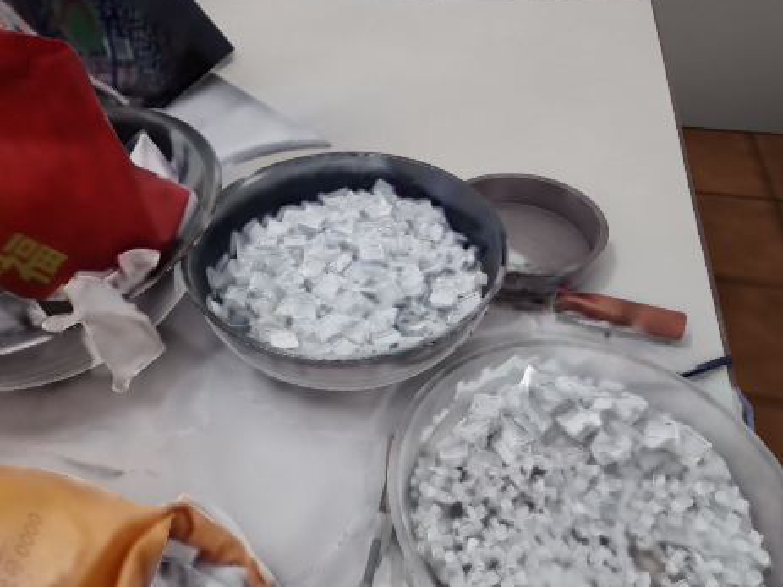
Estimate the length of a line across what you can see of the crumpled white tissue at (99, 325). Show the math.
Actual span ~ 7.5 cm
Endpoints: (64, 294), (145, 365)
Span in the image = sqrt((145 - 64)**2 + (365 - 294)**2) = 108 px
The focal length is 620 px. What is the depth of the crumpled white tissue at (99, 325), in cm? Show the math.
Depth = focal length * actual span / span in the image = 620 * 7.5 / 108 = 43.1 cm
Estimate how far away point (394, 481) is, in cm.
40.4
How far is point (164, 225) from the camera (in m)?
0.48
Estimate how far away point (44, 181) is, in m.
0.43
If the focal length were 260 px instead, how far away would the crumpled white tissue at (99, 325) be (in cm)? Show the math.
Depth = focal length * actual span / span in the image = 260 * 7.5 / 108 = 18.1 cm
